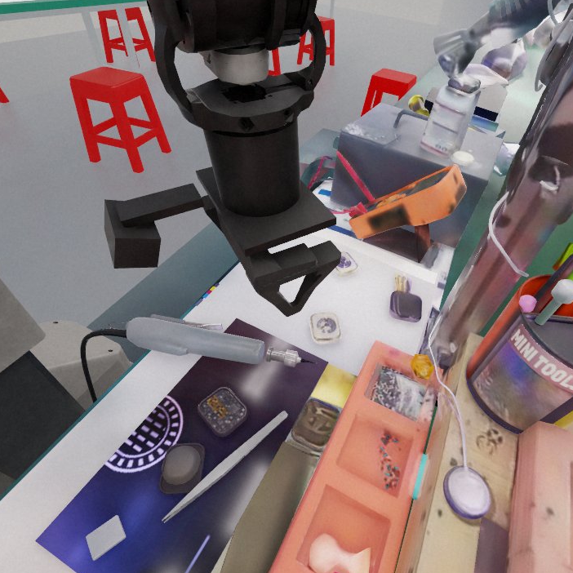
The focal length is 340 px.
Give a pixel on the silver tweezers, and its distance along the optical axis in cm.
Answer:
(209,482), 30.9 cm

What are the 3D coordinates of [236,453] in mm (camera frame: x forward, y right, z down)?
(327, -40, 159)

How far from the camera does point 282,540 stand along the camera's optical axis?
0.28 metres

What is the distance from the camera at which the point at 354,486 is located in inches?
11.32

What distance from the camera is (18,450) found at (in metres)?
0.54

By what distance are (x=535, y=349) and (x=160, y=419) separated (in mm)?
342

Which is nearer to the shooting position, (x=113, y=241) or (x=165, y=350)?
(x=113, y=241)

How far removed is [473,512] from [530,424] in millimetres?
87

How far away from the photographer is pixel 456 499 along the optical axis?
23.7 centimetres

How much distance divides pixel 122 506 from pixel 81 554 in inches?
1.46

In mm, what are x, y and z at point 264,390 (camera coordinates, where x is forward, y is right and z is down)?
(377, -16, 116)

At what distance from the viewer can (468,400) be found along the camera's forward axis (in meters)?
0.30

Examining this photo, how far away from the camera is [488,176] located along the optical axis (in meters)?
0.47

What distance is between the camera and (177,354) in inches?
15.54

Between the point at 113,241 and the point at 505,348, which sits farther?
the point at 505,348

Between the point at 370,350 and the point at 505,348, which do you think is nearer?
the point at 505,348

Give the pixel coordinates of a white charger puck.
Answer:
(468, 490)

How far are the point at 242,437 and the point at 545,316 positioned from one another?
0.29 m

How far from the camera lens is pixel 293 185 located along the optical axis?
226 mm
